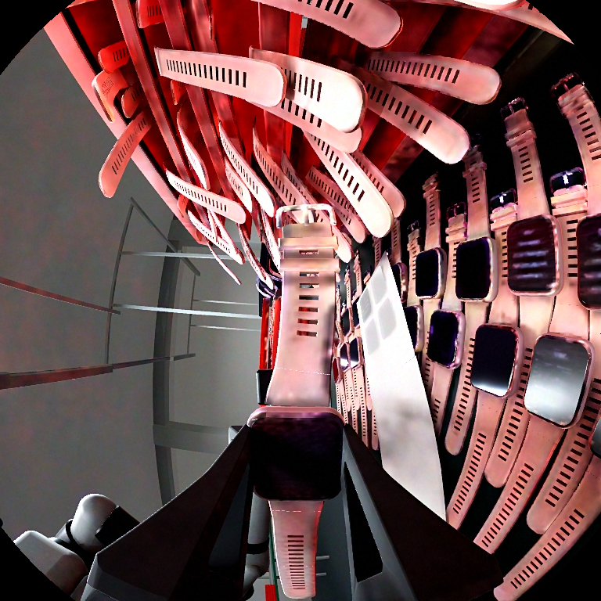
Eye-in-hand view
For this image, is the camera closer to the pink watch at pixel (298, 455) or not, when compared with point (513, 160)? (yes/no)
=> Yes
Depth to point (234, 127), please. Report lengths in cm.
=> 16.4cm
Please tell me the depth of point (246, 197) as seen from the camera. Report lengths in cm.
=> 17.6cm
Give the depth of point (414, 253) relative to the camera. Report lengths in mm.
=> 241mm
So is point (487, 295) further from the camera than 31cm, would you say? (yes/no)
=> No
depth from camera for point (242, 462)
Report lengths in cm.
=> 7.1cm
